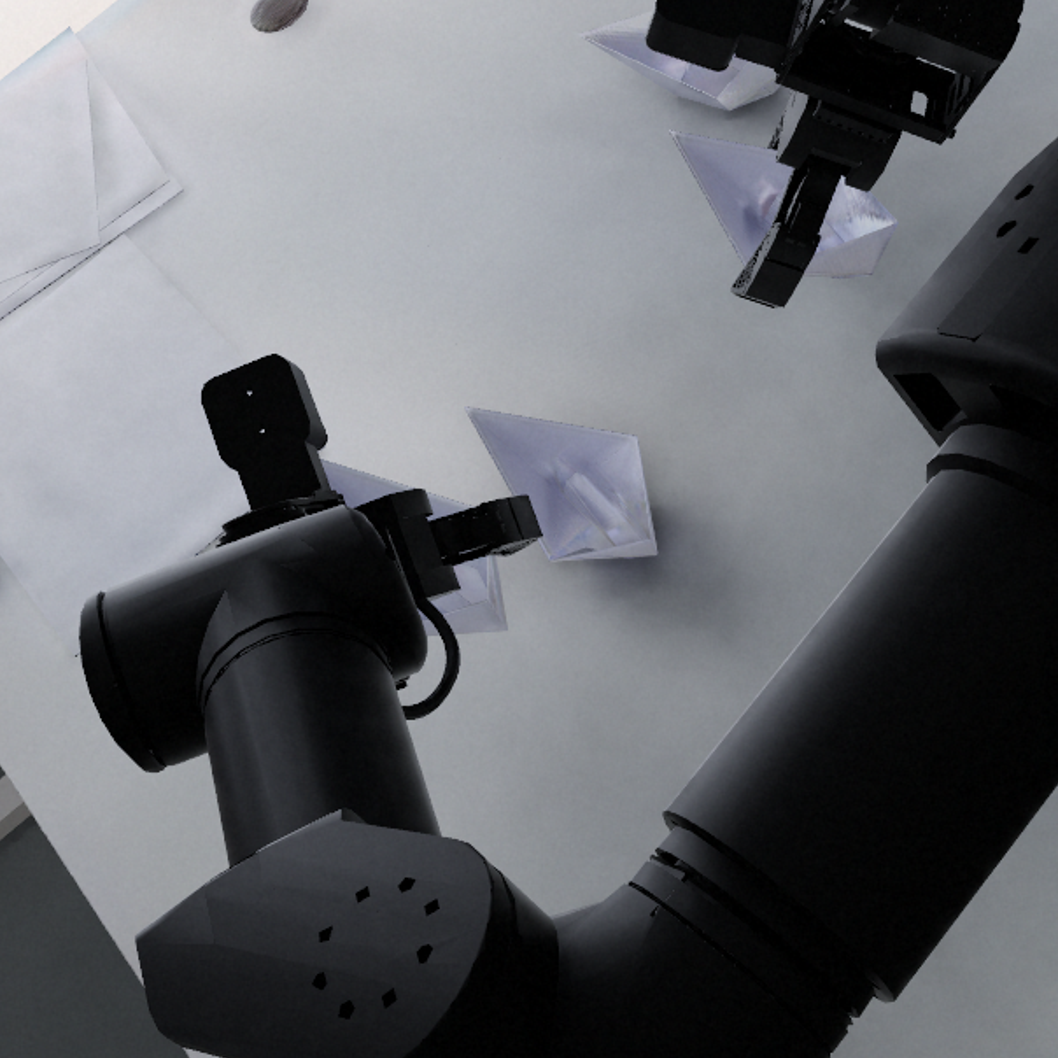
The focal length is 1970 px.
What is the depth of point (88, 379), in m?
1.440
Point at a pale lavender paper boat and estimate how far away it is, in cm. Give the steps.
Location: (587, 510)
Opposite edges: (558, 422), (564, 560)
Apparent span = sqrt((564 - 558)^2 + (560 - 422)^2) = 138 px
Physical span: about 8.5 cm
Distance from the camera = focal length * physical span / apparent span = 1970 * 8.5 / 138 = 121.3 cm
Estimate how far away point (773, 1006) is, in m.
0.536
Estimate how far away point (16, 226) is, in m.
1.552
